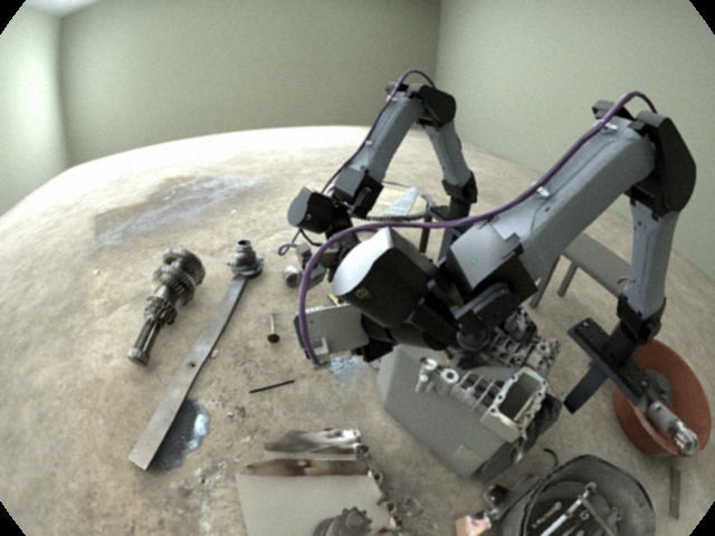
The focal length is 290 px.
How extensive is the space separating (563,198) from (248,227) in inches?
55.44

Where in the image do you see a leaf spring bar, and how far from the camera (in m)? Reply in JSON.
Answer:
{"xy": [159, 422], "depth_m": 0.528}

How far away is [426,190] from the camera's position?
203.6cm

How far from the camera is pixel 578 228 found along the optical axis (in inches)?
8.23

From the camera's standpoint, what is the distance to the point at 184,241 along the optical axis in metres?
1.255

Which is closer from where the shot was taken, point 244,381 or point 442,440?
point 442,440

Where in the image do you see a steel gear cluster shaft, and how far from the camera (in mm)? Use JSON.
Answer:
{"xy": [181, 276], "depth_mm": 830}

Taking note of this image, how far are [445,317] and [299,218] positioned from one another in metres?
0.310

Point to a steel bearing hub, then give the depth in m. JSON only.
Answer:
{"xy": [254, 267], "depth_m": 1.032}

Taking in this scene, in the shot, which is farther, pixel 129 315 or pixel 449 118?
pixel 129 315

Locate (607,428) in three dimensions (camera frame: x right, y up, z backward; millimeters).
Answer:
(721, -463, -540)

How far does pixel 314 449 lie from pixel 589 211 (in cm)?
59.1

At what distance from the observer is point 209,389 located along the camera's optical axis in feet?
2.129

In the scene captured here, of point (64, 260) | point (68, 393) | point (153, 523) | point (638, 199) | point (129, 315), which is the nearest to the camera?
point (638, 199)

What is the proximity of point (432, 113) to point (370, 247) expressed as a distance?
0.410 metres

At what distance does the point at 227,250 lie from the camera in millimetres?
1206

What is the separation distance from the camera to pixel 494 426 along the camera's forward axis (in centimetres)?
39.2

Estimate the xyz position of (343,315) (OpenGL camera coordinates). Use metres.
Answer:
(-0.016, -0.053, -0.324)

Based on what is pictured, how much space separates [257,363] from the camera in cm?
73.9

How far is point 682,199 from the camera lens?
165mm
